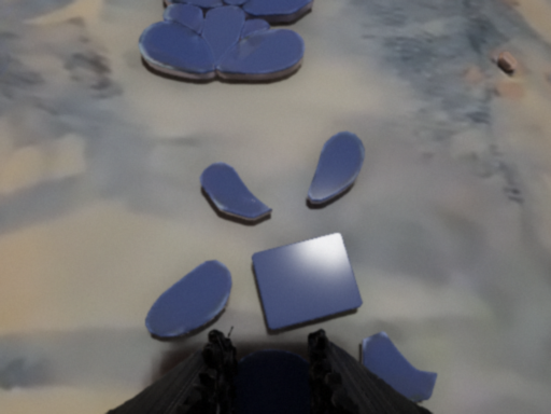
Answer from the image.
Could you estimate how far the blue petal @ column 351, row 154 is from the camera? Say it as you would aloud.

Eleven centimetres

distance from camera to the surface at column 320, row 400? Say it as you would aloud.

Seven centimetres

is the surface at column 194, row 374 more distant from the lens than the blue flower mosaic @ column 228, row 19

No

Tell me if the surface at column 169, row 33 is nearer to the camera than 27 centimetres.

Yes

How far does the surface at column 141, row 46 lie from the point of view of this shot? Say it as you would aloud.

Twelve centimetres

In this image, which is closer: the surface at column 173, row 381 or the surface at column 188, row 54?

The surface at column 173, row 381

